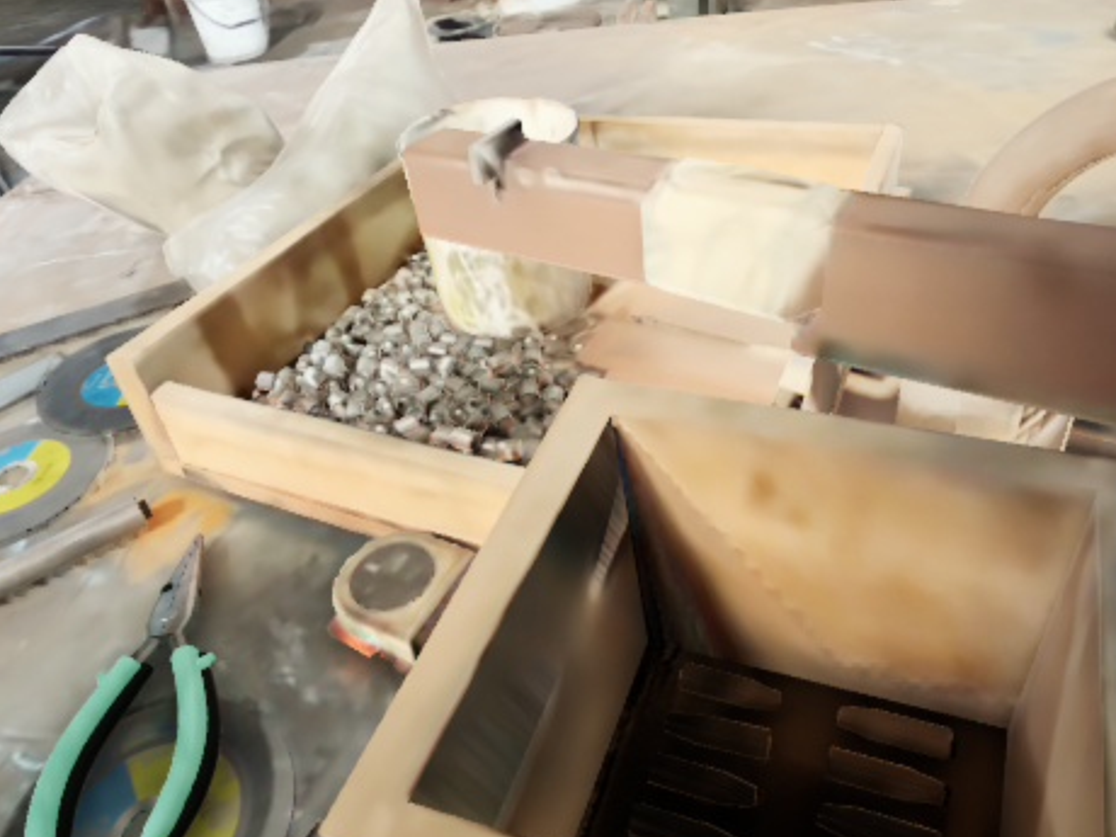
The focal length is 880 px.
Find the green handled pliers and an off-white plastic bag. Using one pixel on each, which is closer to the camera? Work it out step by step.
Green handled pliers: pixel (61, 772), depth ≈ 30.5 cm
Off-white plastic bag: pixel (71, 137), depth ≈ 60.2 cm
Compare the depths: 30.5 < 60.2
Closer: green handled pliers
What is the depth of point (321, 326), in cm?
52.3
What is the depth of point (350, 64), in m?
0.599
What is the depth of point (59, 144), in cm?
58.0
